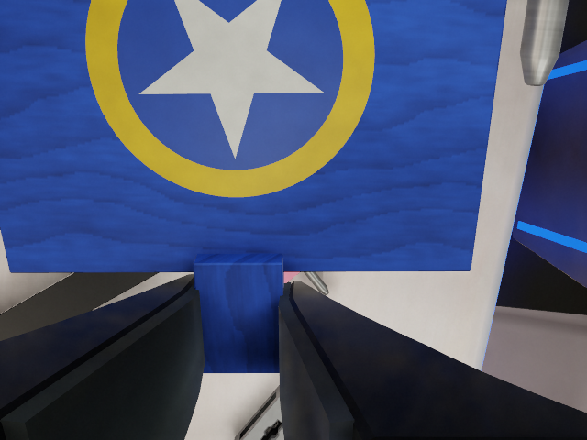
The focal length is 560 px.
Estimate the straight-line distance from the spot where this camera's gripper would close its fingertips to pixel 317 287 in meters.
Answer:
0.176

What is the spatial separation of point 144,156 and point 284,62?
29 millimetres

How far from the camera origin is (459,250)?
10.3cm

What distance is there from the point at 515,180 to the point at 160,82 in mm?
244

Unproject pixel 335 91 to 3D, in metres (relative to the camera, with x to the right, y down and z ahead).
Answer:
(0.007, -0.021, 0.092)

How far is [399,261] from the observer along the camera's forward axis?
104 millimetres

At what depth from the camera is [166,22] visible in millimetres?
88

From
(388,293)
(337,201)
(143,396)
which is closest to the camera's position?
(143,396)

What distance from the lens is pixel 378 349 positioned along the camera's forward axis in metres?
0.067

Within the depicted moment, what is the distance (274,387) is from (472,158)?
23.5cm

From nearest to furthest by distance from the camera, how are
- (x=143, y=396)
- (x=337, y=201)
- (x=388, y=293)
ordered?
(x=143, y=396)
(x=337, y=201)
(x=388, y=293)

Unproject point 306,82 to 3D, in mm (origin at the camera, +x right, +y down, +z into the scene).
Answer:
(2, -22, 91)

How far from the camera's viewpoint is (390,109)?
0.093 metres

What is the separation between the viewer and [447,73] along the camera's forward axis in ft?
0.298

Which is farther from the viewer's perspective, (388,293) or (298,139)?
(388,293)

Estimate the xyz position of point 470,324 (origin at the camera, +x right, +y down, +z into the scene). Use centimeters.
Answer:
(9.5, 5.6, 30.2)

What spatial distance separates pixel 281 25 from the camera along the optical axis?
8.8 cm

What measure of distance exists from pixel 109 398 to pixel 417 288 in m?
0.251

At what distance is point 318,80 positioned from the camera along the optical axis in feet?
0.299

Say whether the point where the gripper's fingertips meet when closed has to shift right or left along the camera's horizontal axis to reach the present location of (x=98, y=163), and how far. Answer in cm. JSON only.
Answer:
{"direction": "left", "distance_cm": 2.4}

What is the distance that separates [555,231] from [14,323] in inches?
27.66

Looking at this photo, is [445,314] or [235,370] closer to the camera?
[235,370]

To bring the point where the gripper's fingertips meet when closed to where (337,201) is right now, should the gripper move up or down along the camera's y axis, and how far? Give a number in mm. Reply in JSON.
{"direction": "up", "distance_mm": 19}

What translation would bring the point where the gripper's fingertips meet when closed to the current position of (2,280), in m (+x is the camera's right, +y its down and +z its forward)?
(-0.142, 0.016, 0.177)

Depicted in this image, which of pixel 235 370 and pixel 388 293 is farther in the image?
pixel 388 293

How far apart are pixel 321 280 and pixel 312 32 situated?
0.212 meters

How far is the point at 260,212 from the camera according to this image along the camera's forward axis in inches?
3.94
